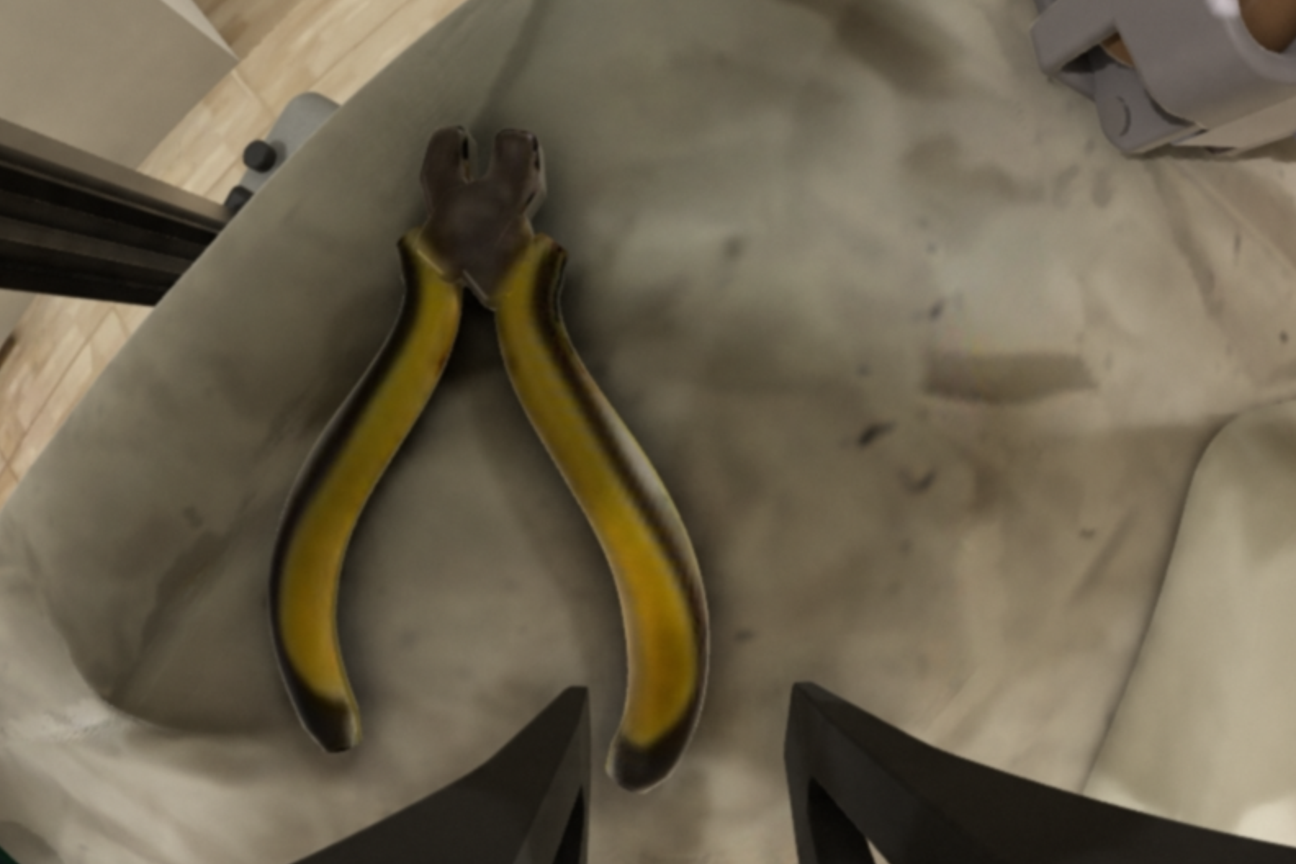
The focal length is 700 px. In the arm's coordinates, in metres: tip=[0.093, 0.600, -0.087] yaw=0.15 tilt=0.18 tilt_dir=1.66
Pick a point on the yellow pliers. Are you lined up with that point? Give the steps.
Yellow pliers: pixel (668, 643)
Going straight down, the gripper lands at: (687, 704)
Error right in the picture ≈ -0.002 m
Error up in the picture ≈ 0.010 m
Picture right, in the arm's axes = (cos(yaw), sin(yaw)) = (cos(0.15), sin(0.15)) = (0.989, 0.149)
Picture up, in the arm's axes = (-sin(yaw), cos(yaw)) = (-0.149, 0.989)
Move = error right × picture right + error up × picture up = -0.002 × (0.989, 0.149) + 0.010 × (-0.149, 0.989) = (-0.003, 0.010) m
Target = tip + move = (0.093, 0.600) + (-0.003, 0.010) = (0.090, 0.610) m
Distance to move = √((-0.003)² + 0.010²) = 0.010 m
Lined up (within 0.02 m)? 0.010 < 0.02, so yes
